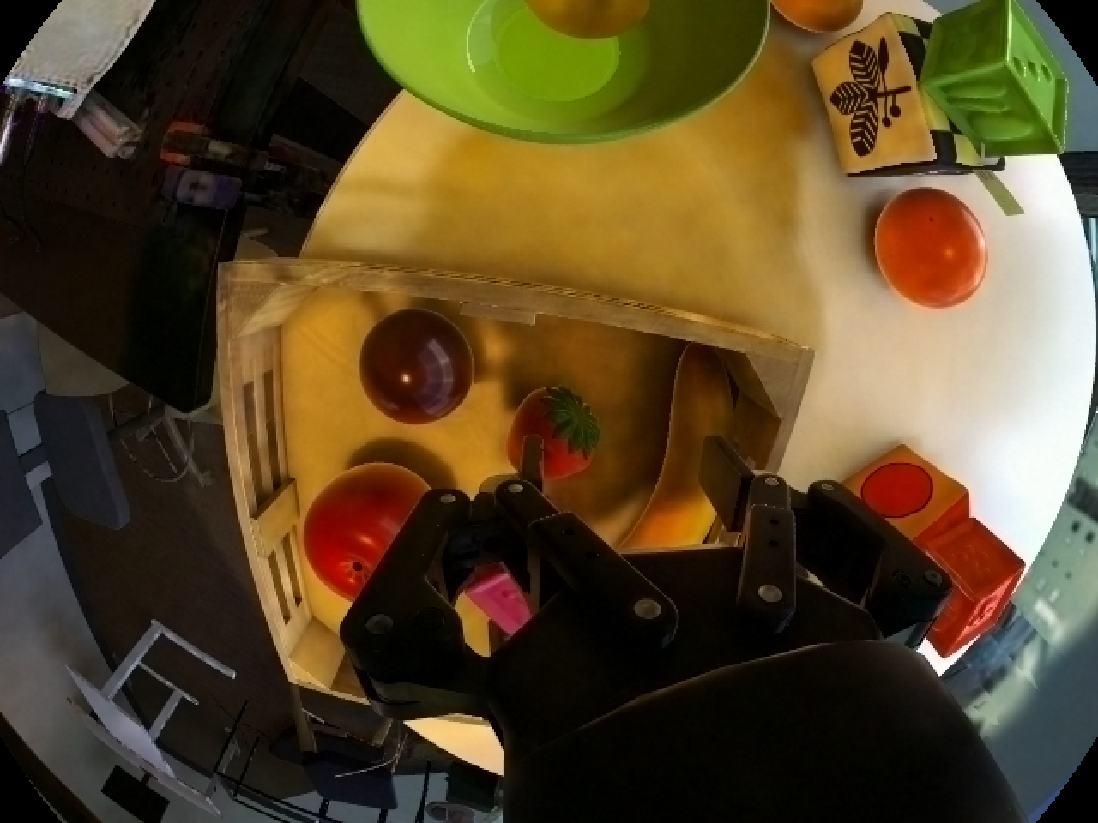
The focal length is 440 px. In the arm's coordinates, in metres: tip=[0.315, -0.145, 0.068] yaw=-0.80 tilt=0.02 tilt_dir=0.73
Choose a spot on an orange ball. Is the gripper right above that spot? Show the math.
Orange ball: at (942, 259)
Spot straight below the gripper: (602, 404)
Gap right in the image ≈ 0.167 m
Gap up in the image ≈ 0.096 m
Image right, in the arm's axes = (cos(yaw), sin(yaw)) = (cos(-0.80), sin(-0.80)) = (0.697, -0.717)
Image up, in the arm's axes = (-sin(yaw), cos(yaw)) = (0.717, 0.697)
Move = gap right × image right + gap up × image up = 0.167 × (0.697, -0.717) + 0.096 × (0.717, 0.697) = (0.185, -0.053) m
Target = tip + move = (0.315, -0.145) + (0.185, -0.053) = (0.500, -0.198) m
Distance to move = √(0.185² + (-0.053)²) = 0.192 m
Lined up (within 0.02 m)? 0.192 ≥ 0.02, so no
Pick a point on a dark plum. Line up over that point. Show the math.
Dark plum: at (429, 383)
Spot straight below the gripper: (602, 404)
Gap right in the image ≈ -0.079 m
Gap up in the image ≈ 0.025 m
Image right, in the arm's axes = (cos(yaw), sin(yaw)) = (cos(-0.80), sin(-0.80)) = (0.697, -0.717)
Image up, in the arm's axes = (-sin(yaw), cos(yaw)) = (0.717, 0.697)
Move = gap right × image right + gap up × image up = -0.079 × (0.697, -0.717) + 0.025 × (0.717, 0.697) = (-0.037, 0.074) m
Target = tip + move = (0.315, -0.145) + (-0.037, 0.074) = (0.278, -0.071) m
Distance to move = √((-0.037)² + 0.074²) = 0.083 m
Already lined up (within 0.02 m)? 0.083 ≥ 0.02, so no
